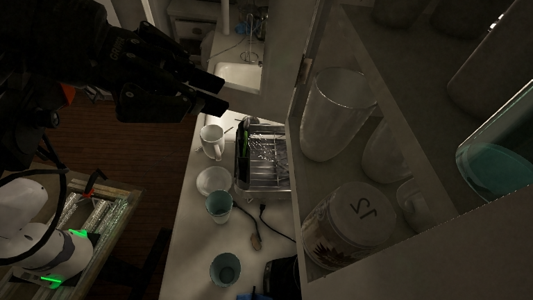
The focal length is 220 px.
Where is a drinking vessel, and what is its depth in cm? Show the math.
Pixel: (345, 102)
Edge pixels: (325, 161), (351, 69)
Span in the image = √((351 − 325)² + (161 − 69)²) = 96 px
Physical span ≈ 15.2 cm
Distance = focal length × physical span / span in the image = 220 × 15.2 / 96 = 34.8 cm
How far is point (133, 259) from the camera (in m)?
1.506
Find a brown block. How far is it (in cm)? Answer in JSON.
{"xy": [257, 246], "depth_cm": 78.3}
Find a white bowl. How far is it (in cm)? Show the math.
Pixel: (209, 176)
Edge pixels: (196, 184), (231, 175)
Span in the image = √((231 − 196)² + (184 − 175)²) = 36 px
Physical span ≈ 13.9 cm
Distance = focal length × physical span / span in the image = 220 × 13.9 / 36 = 84.9 cm
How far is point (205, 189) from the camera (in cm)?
88.5
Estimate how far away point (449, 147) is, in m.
0.164
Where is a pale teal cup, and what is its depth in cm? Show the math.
Pixel: (223, 198)
Edge pixels: (205, 202), (232, 202)
Span in the image = 232 − 205 = 27 px
Physical span ≈ 9.0 cm
Distance = focal length × physical span / span in the image = 220 × 9.0 / 27 = 73.3 cm
